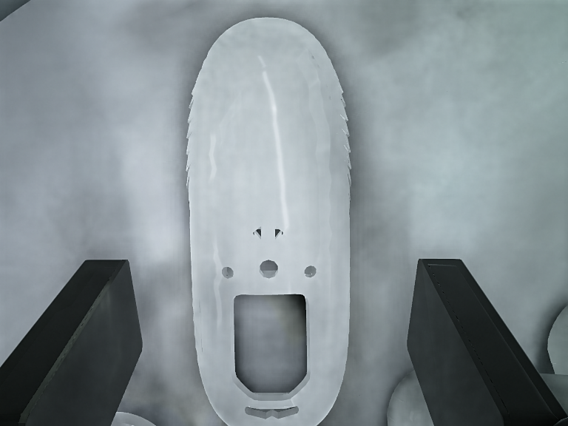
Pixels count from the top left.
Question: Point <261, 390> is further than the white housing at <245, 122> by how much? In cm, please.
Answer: 3.0 cm farther.

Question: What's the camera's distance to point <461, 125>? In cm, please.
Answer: 9.6 cm, roughly.

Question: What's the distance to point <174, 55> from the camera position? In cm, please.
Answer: Approximately 10.2 cm.

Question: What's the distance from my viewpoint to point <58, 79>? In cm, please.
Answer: Around 10.2 cm.

